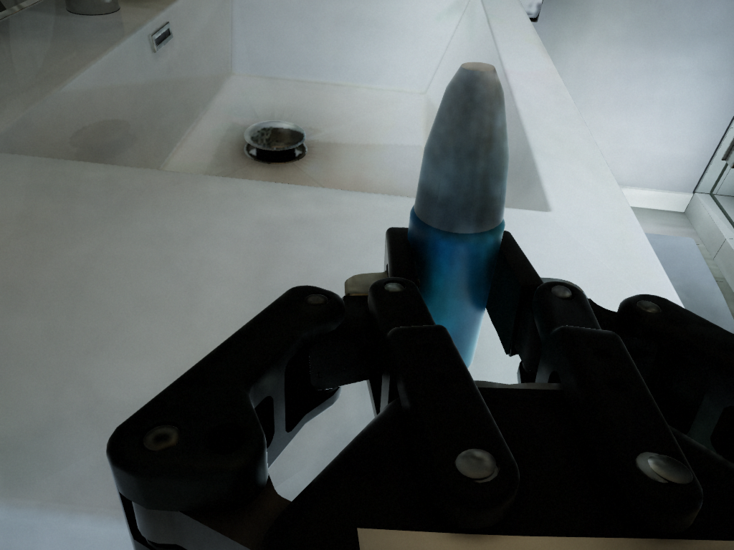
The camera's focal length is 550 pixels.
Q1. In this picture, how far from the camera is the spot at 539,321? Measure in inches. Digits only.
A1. 4.8

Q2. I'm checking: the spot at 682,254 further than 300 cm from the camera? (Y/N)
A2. N

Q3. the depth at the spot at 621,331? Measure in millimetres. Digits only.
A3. 125

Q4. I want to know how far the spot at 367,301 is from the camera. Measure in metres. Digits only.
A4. 0.131

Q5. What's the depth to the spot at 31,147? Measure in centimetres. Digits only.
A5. 35.8

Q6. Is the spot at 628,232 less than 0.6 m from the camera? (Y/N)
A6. Y

